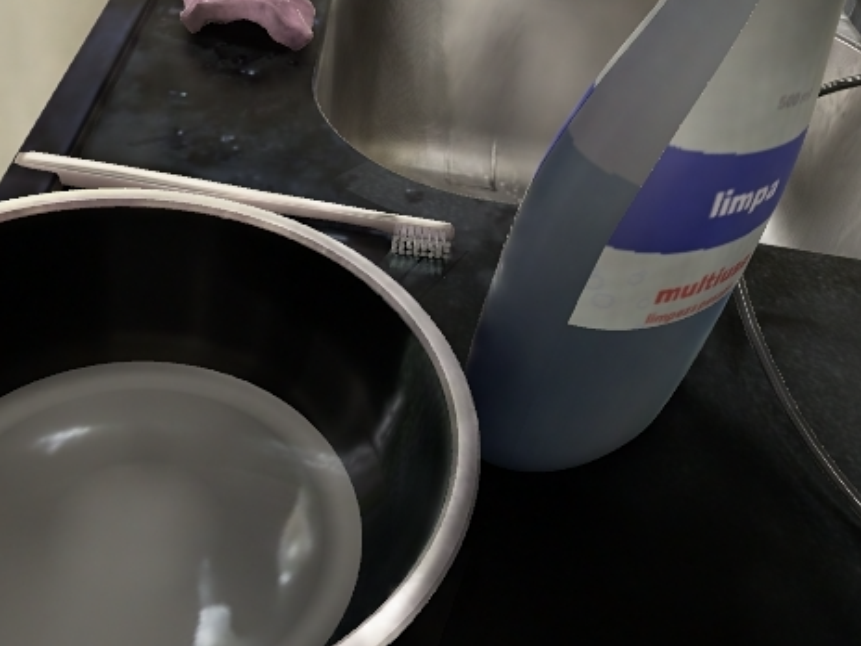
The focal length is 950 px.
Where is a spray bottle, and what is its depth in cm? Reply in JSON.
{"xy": [594, 323], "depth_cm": 27.4}
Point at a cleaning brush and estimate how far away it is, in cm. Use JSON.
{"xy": [420, 229], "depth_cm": 40.2}
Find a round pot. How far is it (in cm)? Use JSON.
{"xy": [77, 370], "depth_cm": 31.1}
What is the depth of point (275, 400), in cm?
31.6
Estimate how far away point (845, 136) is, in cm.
71.8
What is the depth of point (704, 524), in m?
0.325
